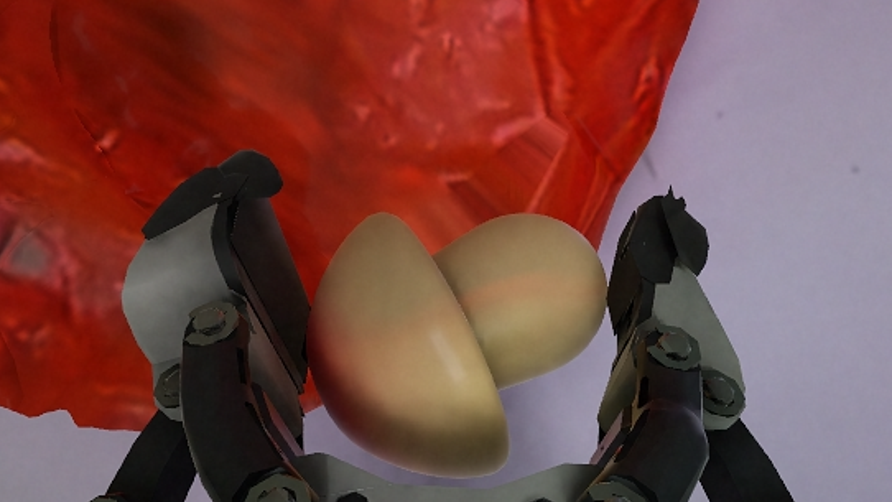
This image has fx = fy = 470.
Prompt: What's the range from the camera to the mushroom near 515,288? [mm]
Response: about 103 mm

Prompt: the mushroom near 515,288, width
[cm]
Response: about 5.4 cm

